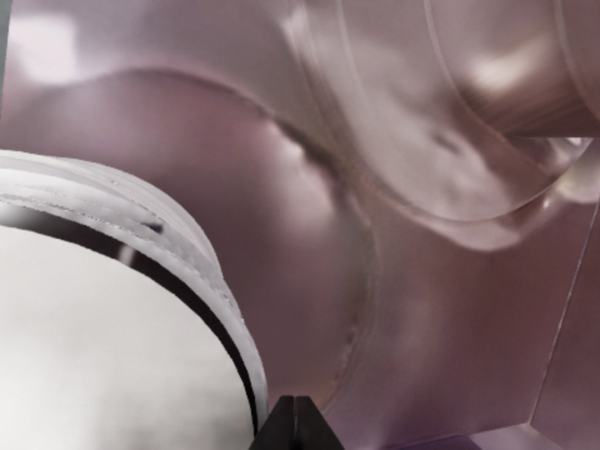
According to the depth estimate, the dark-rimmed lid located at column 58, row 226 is 6.9 centimetres from the camera.
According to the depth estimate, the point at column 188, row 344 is 8.4 centimetres from the camera.
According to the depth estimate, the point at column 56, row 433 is 7.4 centimetres from the camera.
